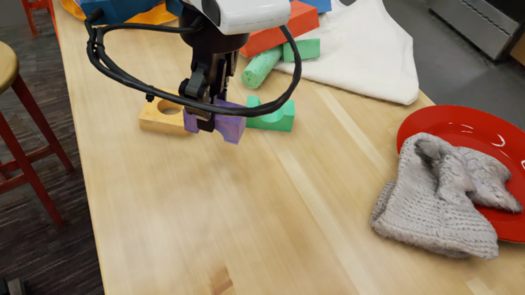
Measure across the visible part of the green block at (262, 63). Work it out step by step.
True size ≈ 3.6 cm
Edges: (253, 57), (270, 70)
Apparent size = √((270 - 253)² + (70 - 57)²) = 21 px
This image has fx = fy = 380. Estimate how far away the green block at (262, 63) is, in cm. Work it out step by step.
Distance = focal length · true size / apparent size = 380 · 3.6 / 21 = 65.1 cm
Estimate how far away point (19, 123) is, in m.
1.818
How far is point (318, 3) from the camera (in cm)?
75.9
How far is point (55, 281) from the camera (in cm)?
136.0
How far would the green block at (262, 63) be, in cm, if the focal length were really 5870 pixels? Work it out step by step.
Distance = focal length · true size / apparent size = 5870 · 3.6 / 21 = 1006.3 cm
